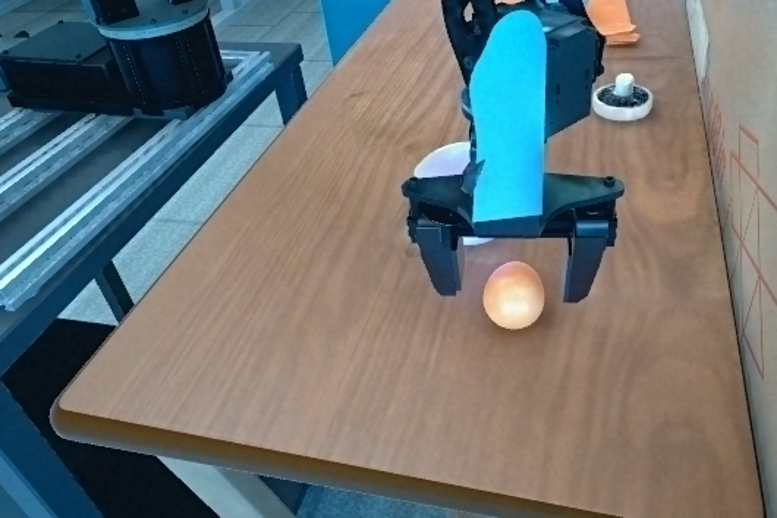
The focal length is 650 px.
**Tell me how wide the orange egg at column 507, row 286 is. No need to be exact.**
1 inch

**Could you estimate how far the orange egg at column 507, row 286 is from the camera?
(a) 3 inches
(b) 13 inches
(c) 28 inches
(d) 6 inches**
b

